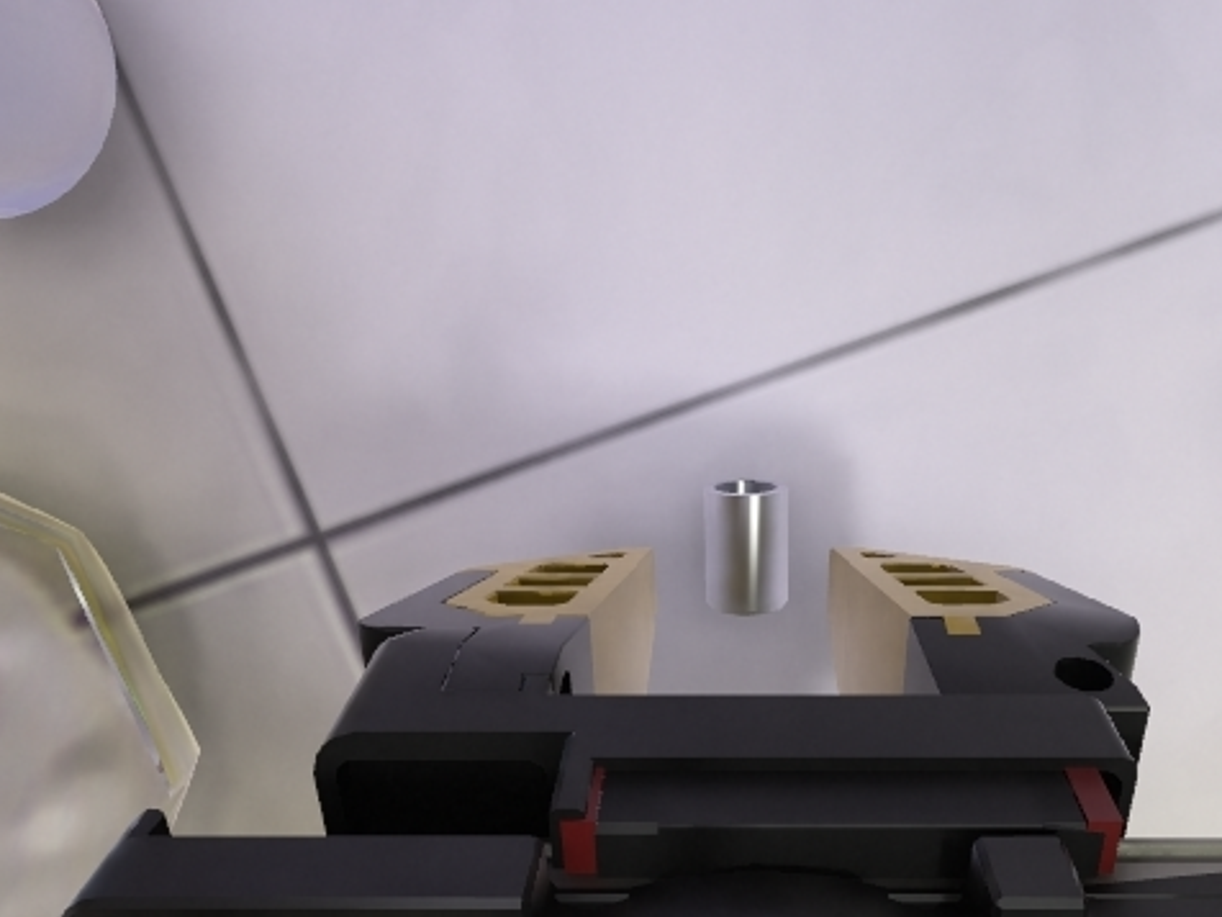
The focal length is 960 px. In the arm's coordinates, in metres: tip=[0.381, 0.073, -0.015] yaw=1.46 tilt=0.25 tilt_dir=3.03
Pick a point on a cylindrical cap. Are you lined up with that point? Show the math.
Cylindrical cap: pixel (730, 507)
Spot straight below the gripper: (741, 565)
Error right in the image ≈ -0.002 m
Error up in the image ≈ 0.012 m
Image right, in the arm's axes = (cos(yaw), sin(yaw)) = (cos(1.46), sin(1.46)) = (0.111, 0.994)
Image up, in the arm's axes = (-sin(yaw), cos(yaw)) = (-0.994, 0.111)
Move = error right × image right + error up × image up = -0.002 × (0.111, 0.994) + 0.012 × (-0.994, 0.111) = (-0.012, -0.001) m
Target = tip + move = (0.381, 0.073) + (-0.012, -0.001) = (0.369, 0.072) m
Distance to move = √((-0.012)² + (-0.001)²) = 0.012 m
Lined up (within 0.02 m)? 0.012 < 0.02, so yes
